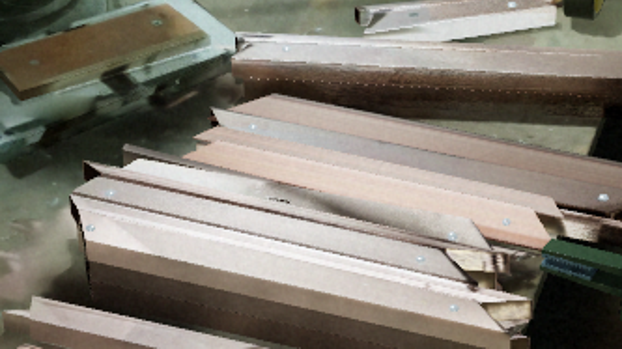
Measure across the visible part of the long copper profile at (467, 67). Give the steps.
Real size ≈ 6.2 cm
Edge pixels: (466, 109), (469, 43)
Apparent size = √((469 − 466)² + (109 − 43)²) = 66 px
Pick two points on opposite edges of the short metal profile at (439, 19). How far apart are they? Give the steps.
Real size ≈ 18.3 cm
Edge pixels: (366, 26), (556, 8)
Apparent size = √((556 − 366)² + (26 − 8)²) = 191 px
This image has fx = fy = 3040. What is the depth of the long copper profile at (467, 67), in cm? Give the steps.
Depth = focal length × real size ÷ apparent size = 3040 × 6.2 ÷ 66 = 285.6 cm
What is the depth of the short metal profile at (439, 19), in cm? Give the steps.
Depth = focal length × real size ÷ apparent size = 3040 × 18.3 ÷ 191 = 291.3 cm
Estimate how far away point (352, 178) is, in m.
2.678
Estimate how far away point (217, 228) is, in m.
2.585
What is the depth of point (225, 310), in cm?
256.8
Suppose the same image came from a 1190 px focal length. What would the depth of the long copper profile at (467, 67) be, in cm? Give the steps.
Depth = focal length × real size ÷ apparent size = 1190 × 6.2 ÷ 66 = 111.8 cm
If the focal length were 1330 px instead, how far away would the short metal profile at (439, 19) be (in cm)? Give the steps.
Depth = focal length × real size ÷ apparent size = 1330 × 18.3 ÷ 191 = 127.4 cm
